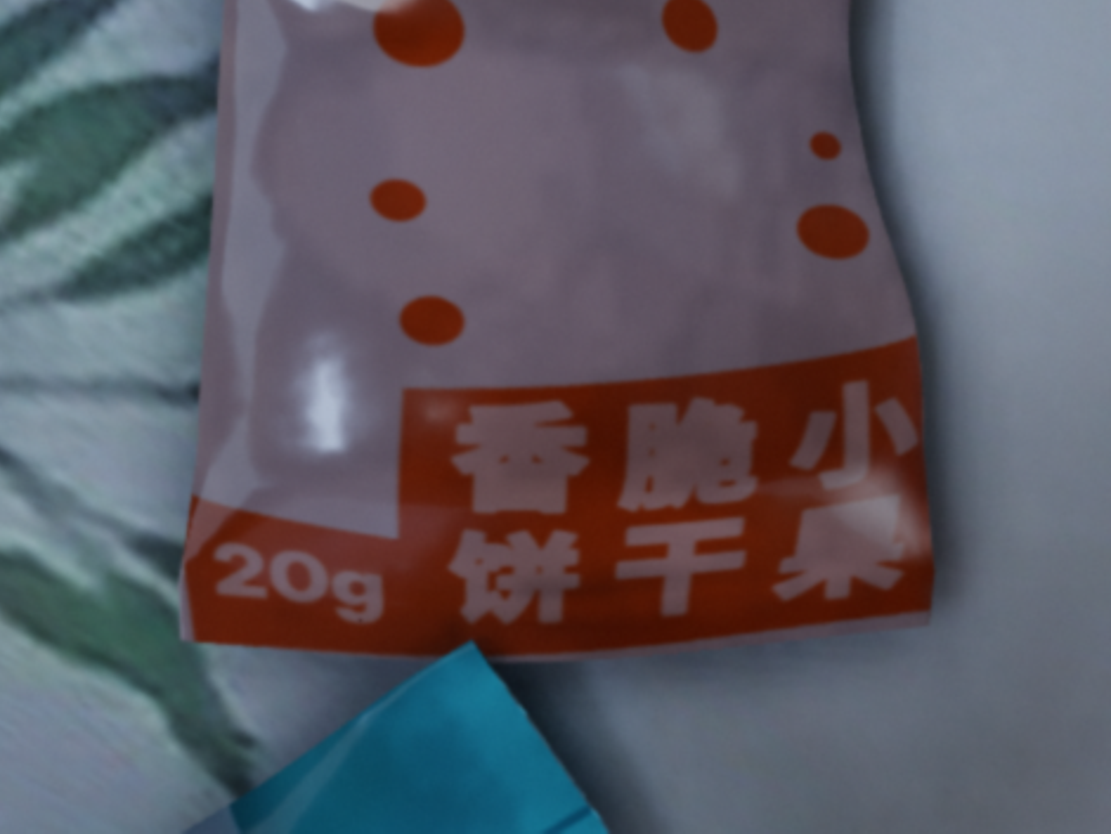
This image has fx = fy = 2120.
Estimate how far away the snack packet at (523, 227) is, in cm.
16.3
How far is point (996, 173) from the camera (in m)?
0.173
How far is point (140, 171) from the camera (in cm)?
17.0
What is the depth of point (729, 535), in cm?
16.4
